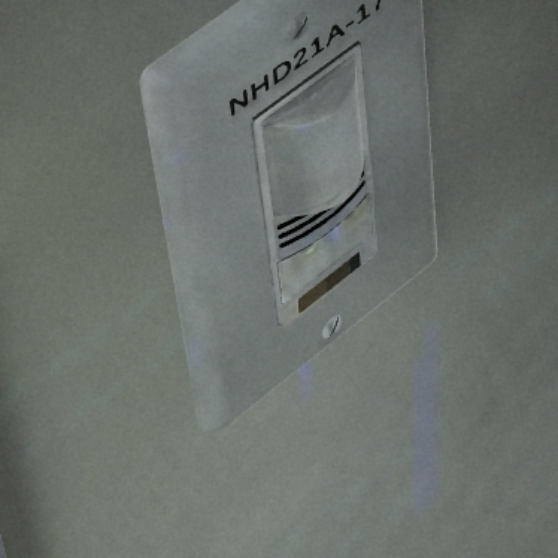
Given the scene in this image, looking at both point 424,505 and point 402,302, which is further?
point 424,505

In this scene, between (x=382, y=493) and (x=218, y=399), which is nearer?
(x=218, y=399)

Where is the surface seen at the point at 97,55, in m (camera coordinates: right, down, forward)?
(-0.036, -0.044, 0.522)

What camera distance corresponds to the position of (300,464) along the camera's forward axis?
2.170 ft

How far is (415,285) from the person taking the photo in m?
0.657

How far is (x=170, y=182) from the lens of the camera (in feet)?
1.822

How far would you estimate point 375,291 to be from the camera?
0.632m

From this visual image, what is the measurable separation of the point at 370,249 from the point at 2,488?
107mm

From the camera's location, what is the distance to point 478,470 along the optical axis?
0.733 meters

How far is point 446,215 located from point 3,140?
16.6 cm

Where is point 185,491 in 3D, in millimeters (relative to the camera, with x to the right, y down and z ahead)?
(-22, 51, 629)

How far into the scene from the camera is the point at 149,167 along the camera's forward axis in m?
0.553

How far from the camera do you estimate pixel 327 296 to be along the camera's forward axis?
2.028 ft

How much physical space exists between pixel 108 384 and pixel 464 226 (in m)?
0.119

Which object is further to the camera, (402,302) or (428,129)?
(402,302)

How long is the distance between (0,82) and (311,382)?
165 mm

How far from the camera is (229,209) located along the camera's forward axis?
571 millimetres
